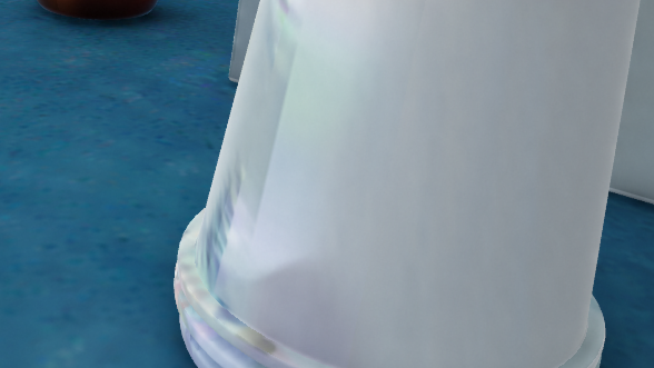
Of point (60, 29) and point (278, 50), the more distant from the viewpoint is point (60, 29).
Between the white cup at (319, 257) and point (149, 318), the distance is 4.6 cm.
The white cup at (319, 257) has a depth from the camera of 11.7 cm.
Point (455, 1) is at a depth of 10.2 cm.
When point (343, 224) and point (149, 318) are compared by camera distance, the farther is point (149, 318).
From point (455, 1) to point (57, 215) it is 10.9 cm.
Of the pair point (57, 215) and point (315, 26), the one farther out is point (57, 215).
